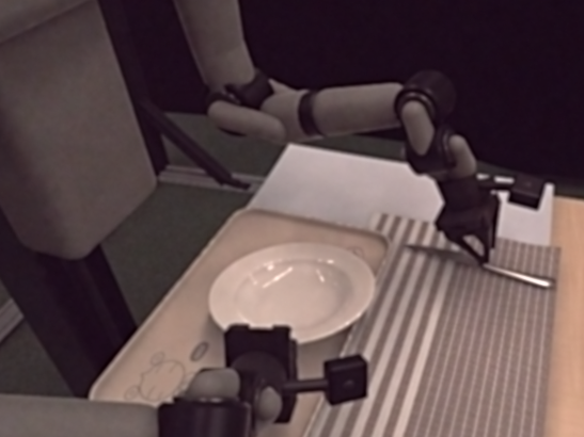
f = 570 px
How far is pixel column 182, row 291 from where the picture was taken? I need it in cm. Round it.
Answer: ~84 cm
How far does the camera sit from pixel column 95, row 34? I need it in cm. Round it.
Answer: ~69 cm
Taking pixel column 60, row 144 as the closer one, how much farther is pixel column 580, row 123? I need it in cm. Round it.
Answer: ~111 cm
